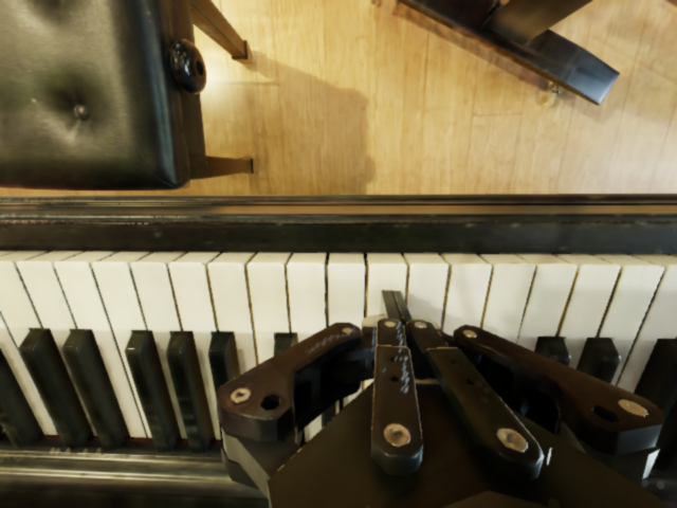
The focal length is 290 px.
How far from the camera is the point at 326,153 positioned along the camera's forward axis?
861 millimetres

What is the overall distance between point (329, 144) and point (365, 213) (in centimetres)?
73.7

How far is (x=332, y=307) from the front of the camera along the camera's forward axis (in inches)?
6.86

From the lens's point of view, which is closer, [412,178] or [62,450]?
[62,450]

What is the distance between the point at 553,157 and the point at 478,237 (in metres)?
0.902

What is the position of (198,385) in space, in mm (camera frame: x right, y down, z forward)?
(-98, 92, 200)

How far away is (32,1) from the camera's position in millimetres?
357

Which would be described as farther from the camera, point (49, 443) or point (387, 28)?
point (387, 28)

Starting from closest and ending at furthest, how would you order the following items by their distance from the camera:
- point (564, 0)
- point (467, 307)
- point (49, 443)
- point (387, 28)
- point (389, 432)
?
point (389, 432) → point (467, 307) → point (49, 443) → point (564, 0) → point (387, 28)

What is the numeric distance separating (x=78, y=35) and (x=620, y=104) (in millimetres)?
1200

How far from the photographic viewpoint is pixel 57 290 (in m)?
0.178

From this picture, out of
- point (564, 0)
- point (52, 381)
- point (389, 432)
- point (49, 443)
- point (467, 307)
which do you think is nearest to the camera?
point (389, 432)

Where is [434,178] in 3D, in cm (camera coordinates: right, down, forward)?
(29.1, -23.0, 87.0)

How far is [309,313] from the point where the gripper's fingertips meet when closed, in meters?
0.049

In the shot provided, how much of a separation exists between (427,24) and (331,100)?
31.1cm

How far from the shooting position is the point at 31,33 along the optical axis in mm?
365

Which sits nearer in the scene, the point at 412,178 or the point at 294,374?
the point at 294,374

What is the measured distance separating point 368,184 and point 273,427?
85.6 cm

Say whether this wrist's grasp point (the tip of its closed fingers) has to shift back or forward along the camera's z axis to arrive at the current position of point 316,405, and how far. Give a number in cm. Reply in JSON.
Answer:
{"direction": "back", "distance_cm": 6.3}

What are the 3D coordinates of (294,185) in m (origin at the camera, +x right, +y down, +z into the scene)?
(-0.137, -0.213, 0.892)

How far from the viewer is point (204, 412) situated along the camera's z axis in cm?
20.9

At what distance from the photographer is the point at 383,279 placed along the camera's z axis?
167mm

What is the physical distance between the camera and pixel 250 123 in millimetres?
843

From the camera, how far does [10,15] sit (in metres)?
0.360

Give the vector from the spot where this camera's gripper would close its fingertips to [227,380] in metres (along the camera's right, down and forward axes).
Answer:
(-0.102, 0.051, 0.018)

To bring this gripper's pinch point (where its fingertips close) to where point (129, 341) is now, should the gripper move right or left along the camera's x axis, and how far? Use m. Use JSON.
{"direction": "left", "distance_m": 0.164}

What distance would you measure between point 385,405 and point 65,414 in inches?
10.07
